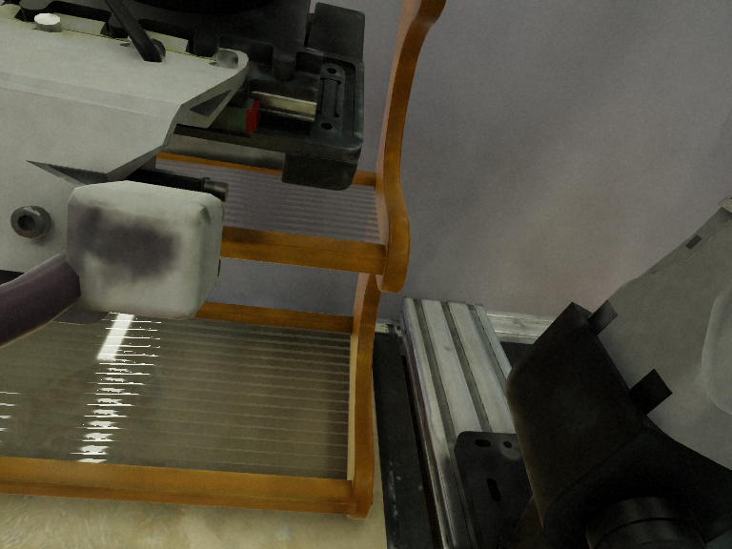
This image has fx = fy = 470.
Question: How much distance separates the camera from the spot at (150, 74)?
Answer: 93 mm.

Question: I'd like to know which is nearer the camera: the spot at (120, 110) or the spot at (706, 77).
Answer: The spot at (120, 110).

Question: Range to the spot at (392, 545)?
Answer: 287 mm.

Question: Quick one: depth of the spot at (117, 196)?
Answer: 64 mm.

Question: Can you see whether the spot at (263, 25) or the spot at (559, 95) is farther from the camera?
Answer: The spot at (559, 95).

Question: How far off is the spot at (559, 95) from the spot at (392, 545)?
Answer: 380 mm.

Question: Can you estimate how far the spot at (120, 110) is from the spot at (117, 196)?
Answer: 24 mm.

